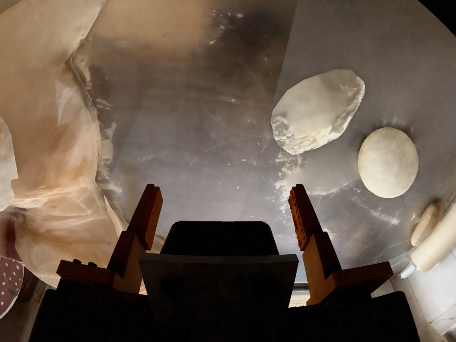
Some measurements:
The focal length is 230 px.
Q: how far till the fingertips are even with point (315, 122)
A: 16.1 cm
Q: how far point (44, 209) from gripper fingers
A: 34.7 cm
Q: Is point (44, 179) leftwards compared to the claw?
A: yes
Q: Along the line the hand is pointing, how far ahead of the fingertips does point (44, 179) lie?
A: 7.4 cm
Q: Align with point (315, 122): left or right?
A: right
